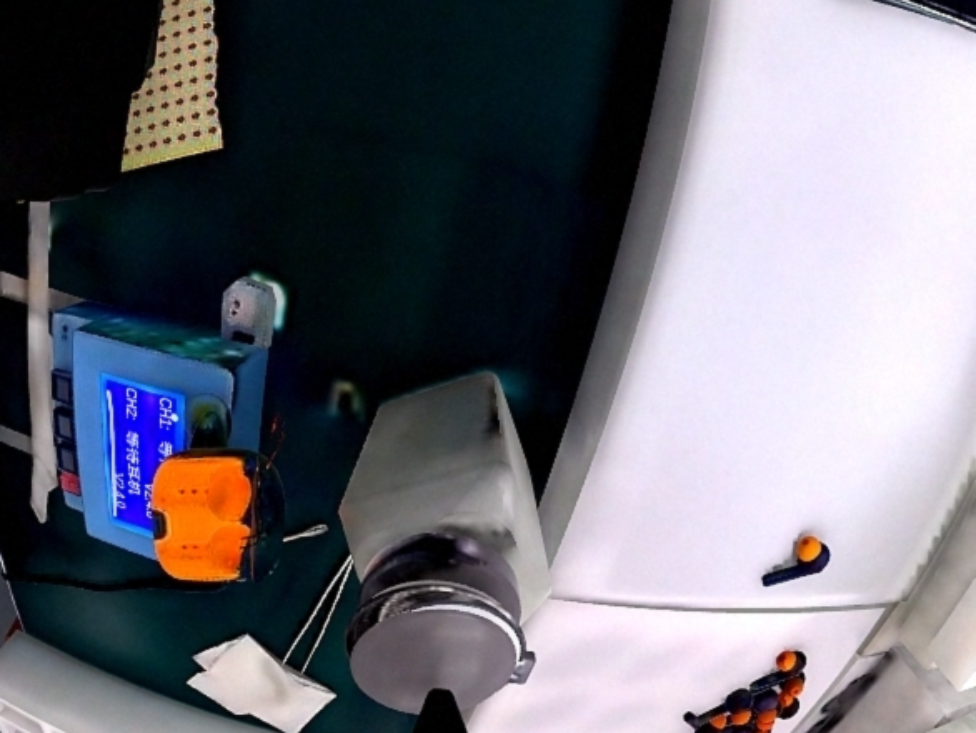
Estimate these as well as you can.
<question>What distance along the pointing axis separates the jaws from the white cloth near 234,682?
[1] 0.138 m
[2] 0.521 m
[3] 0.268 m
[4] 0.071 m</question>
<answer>[1] 0.138 m</answer>
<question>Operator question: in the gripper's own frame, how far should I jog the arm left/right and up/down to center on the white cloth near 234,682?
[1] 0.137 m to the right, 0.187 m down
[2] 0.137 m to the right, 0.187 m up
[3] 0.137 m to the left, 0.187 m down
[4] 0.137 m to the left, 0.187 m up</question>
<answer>[3] 0.137 m to the left, 0.187 m down</answer>
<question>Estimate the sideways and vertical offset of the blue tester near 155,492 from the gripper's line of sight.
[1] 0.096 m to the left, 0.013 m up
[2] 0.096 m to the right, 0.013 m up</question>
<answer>[1] 0.096 m to the left, 0.013 m up</answer>
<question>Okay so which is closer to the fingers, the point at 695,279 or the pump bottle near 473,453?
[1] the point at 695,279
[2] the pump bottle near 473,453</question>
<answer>[2] the pump bottle near 473,453</answer>
